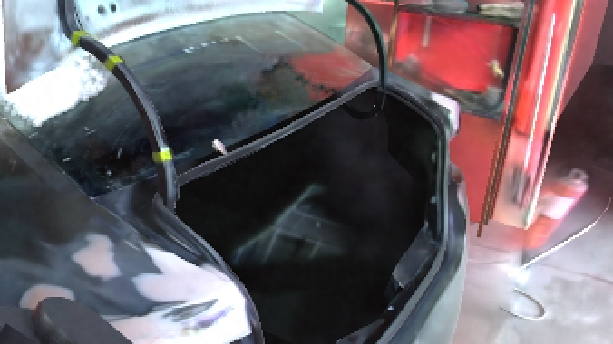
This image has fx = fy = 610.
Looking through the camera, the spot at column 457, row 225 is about 1.9m away.
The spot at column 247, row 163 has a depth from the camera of 2.2m.
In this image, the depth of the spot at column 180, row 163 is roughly 1.1m.
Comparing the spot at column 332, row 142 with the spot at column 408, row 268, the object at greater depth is the spot at column 332, row 142.
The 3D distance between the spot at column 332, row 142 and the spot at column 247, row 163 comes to 0.4m.
